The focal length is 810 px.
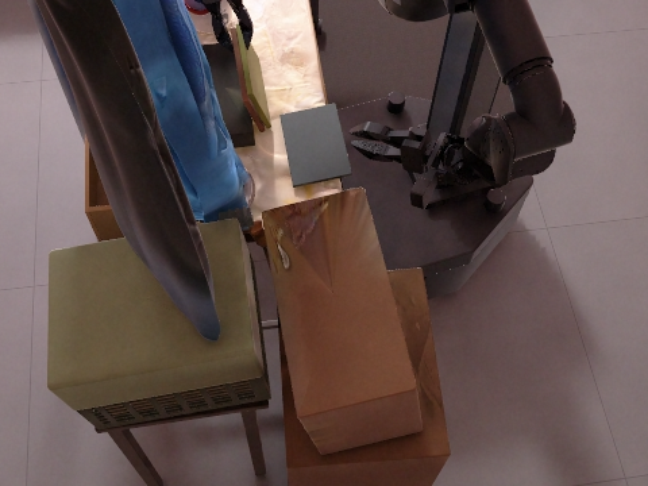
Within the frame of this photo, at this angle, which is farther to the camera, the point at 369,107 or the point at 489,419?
the point at 369,107

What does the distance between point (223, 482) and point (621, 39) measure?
2126 mm

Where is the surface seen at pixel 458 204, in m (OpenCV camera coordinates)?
(0.380, -0.109, 2.283)

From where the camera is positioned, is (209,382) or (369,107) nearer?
(209,382)

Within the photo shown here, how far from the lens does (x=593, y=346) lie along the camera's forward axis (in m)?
2.388

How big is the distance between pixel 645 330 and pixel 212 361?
1.564m

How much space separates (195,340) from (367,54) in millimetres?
1799

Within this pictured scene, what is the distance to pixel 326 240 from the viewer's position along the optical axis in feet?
4.944

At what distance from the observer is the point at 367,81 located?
9.385 feet

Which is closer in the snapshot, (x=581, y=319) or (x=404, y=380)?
(x=404, y=380)

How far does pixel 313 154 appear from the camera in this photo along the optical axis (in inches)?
69.83

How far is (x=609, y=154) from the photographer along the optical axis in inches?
107.55

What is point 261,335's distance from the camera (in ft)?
5.378

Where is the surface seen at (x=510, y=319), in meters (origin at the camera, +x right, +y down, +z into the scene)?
(0.563, 0.230, 2.426)

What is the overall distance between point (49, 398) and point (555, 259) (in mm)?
1561

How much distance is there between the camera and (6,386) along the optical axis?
2297 mm

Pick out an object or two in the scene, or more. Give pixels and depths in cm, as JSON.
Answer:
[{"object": "green book", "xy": [255, 80], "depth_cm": 179.5}, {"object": "cardboard box", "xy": [373, 390], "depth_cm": 136.9}, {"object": "stool", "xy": [119, 436], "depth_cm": 170.6}]

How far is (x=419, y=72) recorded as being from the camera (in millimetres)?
2887
